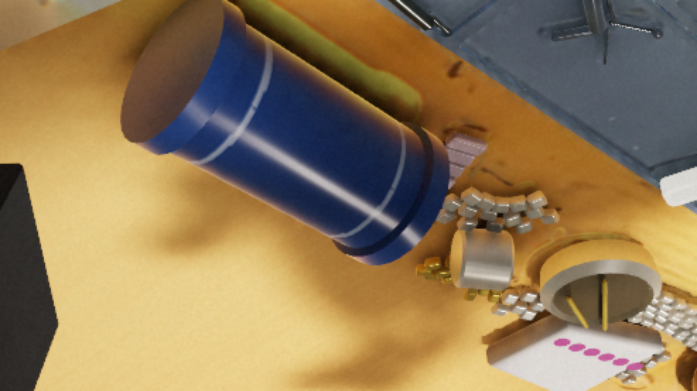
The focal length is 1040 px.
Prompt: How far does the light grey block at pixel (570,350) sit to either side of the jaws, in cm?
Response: 6.4 centimetres right

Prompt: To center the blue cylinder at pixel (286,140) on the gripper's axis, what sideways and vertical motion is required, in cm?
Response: 2.6 centimetres left, 6.7 centimetres down

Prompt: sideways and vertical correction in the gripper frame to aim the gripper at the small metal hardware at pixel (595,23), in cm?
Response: 4.5 centimetres right, 4.8 centimetres down

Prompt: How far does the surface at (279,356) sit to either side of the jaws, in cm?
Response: 3.7 centimetres left

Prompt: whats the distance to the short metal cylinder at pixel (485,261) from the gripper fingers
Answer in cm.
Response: 22.8 centimetres

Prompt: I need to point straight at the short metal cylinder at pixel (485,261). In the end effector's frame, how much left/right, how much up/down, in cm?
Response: 2.8 centimetres right, 13.2 centimetres down

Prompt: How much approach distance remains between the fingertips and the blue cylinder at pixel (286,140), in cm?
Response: 13.8 centimetres

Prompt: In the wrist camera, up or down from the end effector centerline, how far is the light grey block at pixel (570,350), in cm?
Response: 19.0 centimetres down

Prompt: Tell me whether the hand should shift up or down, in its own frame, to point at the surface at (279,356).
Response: down

